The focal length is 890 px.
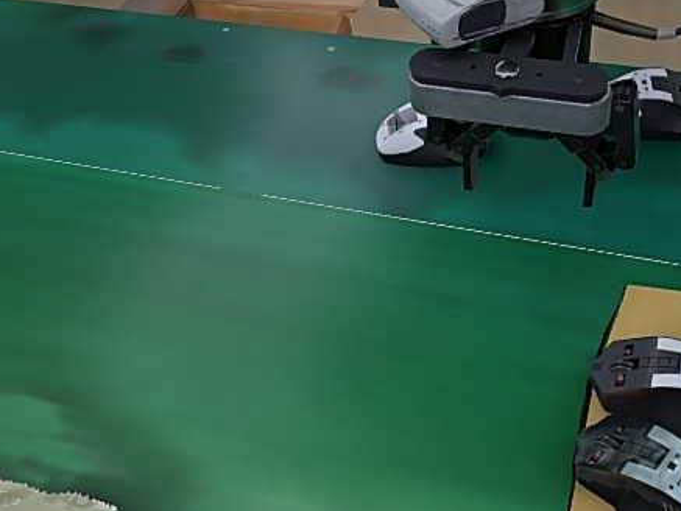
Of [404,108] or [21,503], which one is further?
[404,108]

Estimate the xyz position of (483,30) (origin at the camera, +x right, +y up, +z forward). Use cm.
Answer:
(8.4, 13.2, 51.7)

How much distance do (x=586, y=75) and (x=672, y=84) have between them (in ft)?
1.339

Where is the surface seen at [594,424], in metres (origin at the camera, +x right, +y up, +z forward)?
(0.180, -0.120, 0.618)

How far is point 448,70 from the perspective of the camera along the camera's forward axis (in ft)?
1.719

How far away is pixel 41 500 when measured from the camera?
615 mm

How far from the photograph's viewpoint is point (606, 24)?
1.816 feet

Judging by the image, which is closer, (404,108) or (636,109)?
(636,109)

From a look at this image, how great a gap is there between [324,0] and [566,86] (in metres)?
1.414

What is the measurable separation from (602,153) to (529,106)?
0.136 metres

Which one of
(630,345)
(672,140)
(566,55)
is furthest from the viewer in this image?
(672,140)

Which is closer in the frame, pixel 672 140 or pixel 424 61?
pixel 424 61

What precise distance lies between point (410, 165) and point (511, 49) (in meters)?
0.357

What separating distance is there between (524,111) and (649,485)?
249 mm

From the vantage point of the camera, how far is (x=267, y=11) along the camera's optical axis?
6.003 feet

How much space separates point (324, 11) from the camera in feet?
5.866

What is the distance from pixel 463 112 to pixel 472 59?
0.032m

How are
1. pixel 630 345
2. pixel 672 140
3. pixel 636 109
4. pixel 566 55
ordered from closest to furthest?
1. pixel 566 55
2. pixel 636 109
3. pixel 630 345
4. pixel 672 140

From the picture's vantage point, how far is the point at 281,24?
1.839 meters

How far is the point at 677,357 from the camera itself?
24.37 inches

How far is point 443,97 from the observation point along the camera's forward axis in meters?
0.531

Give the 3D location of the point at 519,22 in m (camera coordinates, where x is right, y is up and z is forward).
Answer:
(0.106, 0.138, 0.519)

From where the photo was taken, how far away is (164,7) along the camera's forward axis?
187.4 centimetres
